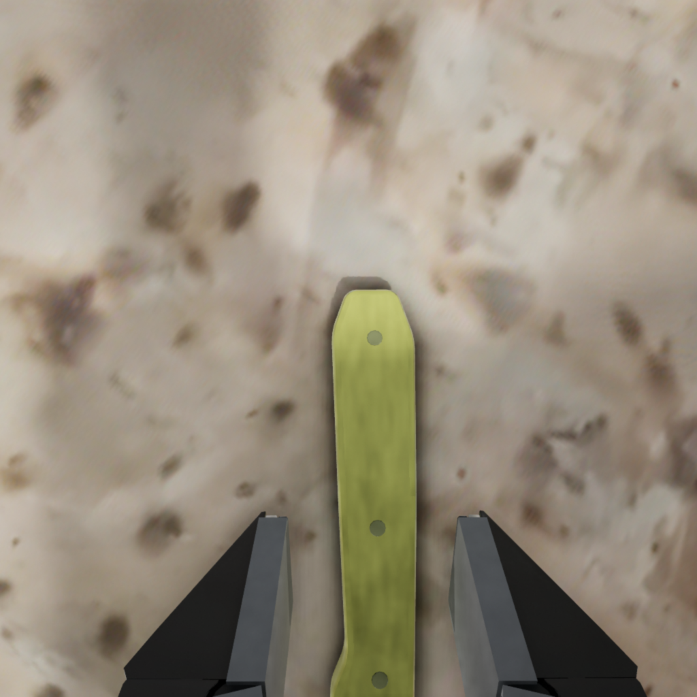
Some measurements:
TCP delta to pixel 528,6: Right 4.8 cm, up 11.5 cm and forward 10.2 cm
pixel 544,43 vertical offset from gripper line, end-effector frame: Up 10.5 cm
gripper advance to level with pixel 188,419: 3.6 cm
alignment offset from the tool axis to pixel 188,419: Left 4.8 cm and up 1.4 cm
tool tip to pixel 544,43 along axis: 9.5 cm
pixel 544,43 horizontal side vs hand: Right
